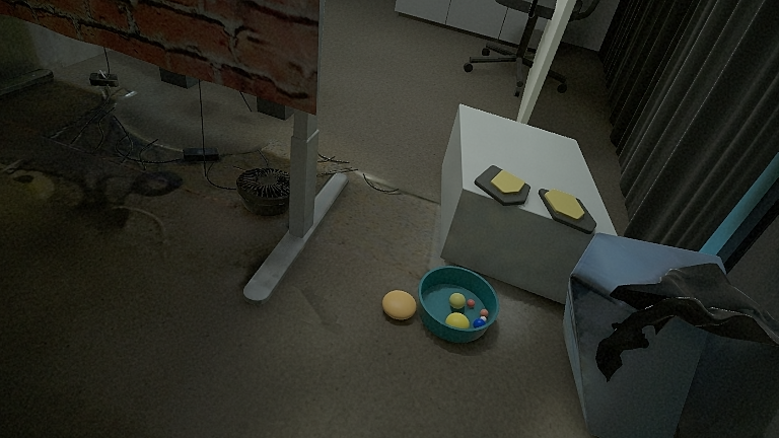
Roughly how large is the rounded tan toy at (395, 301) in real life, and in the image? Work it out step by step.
Actual span ≈ 9.5 cm
Edge pixels: (387, 293), (410, 316)
Span in pixels = √((410 − 387)² + (316 − 293)²) = 33 px
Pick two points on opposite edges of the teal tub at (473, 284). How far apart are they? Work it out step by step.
Actual span ≈ 22.8 cm
Edge pixels: (418, 291), (495, 317)
Span in pixels = √((495 − 418)² + (317 − 291)²) = 81 px
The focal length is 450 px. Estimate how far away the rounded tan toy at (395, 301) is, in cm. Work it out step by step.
Distance from the camera = focal length × actual span ÷ span in pixels = 450 × 9.5 ÷ 33 = 129.5 cm
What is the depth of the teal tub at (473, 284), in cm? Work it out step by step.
Distance from the camera = focal length × actual span ÷ span in pixels = 450 × 22.8 ÷ 81 = 126.7 cm
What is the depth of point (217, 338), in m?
1.149
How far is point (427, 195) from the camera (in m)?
1.754
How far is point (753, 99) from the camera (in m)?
1.156
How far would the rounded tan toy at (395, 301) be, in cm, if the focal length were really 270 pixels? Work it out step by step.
Distance from the camera = focal length × actual span ÷ span in pixels = 270 × 9.5 ÷ 33 = 77.7 cm
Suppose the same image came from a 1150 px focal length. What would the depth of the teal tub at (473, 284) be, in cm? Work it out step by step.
Distance from the camera = focal length × actual span ÷ span in pixels = 1150 × 22.8 ÷ 81 = 323.7 cm
